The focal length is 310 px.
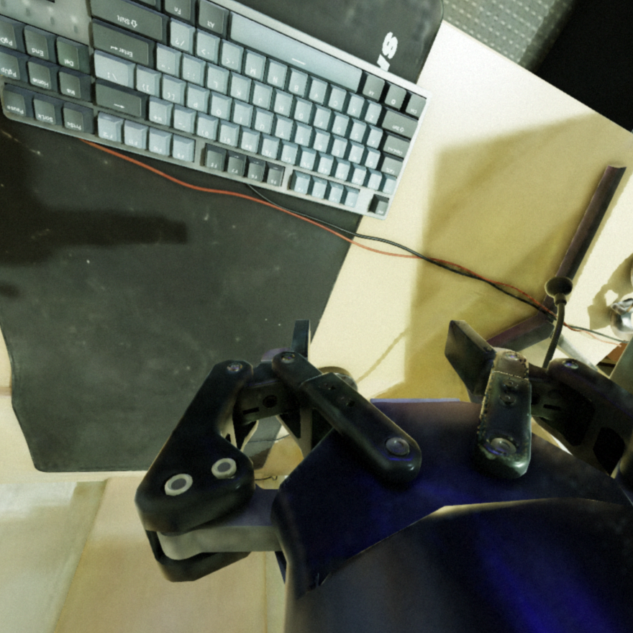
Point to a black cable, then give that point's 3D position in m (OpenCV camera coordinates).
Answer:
(490,283), at (0.287, -0.053, 0.498)

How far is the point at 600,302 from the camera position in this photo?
57.3 cm

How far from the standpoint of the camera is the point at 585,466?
74mm

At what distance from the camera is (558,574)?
3.1cm

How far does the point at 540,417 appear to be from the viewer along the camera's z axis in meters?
0.118

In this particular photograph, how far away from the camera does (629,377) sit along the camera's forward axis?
452 mm

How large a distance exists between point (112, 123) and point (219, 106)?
0.089 m

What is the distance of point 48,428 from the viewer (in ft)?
1.699

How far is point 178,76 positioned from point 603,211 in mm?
551

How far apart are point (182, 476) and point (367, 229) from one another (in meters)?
0.388

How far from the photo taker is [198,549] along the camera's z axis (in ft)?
0.234

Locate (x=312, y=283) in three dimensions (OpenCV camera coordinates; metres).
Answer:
(-0.004, -0.046, 0.450)

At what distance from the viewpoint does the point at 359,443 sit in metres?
0.076

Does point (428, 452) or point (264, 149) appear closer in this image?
point (428, 452)

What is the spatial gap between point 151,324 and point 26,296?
0.135 meters

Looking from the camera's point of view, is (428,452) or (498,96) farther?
(498,96)

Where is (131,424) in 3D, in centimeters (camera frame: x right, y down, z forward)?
(-30.7, 18.1, 54.0)

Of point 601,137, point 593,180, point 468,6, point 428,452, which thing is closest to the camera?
point 428,452
